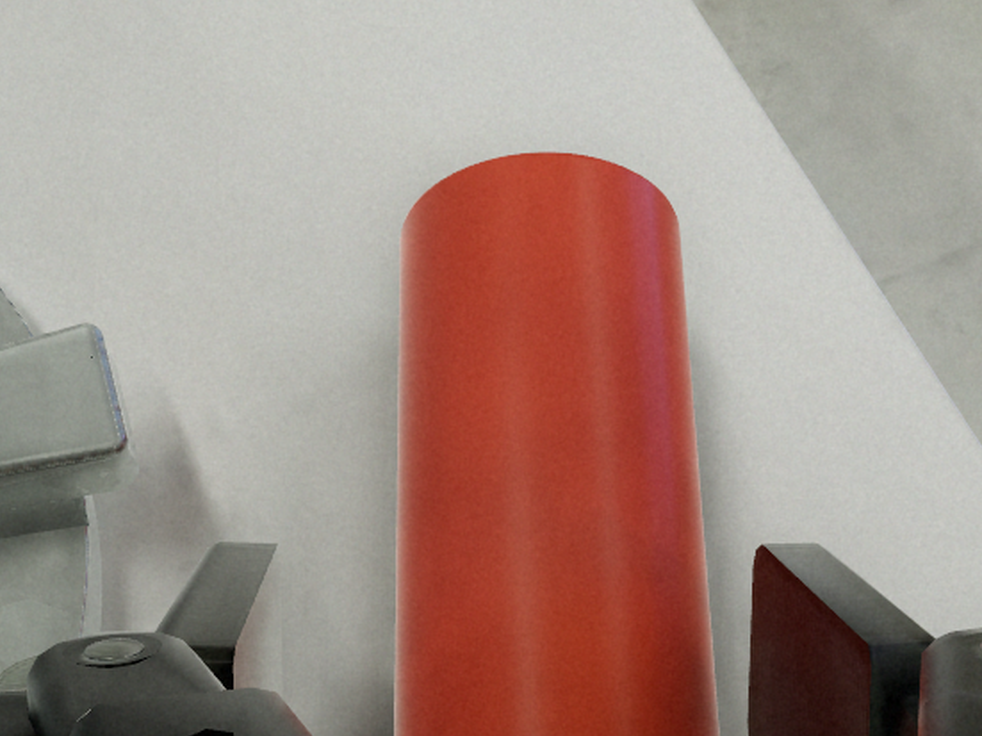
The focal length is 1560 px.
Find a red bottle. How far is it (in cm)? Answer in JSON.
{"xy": [599, 622], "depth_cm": 15.2}
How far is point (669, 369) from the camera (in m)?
0.173
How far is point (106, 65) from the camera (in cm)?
22.6
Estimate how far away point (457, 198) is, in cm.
18.2
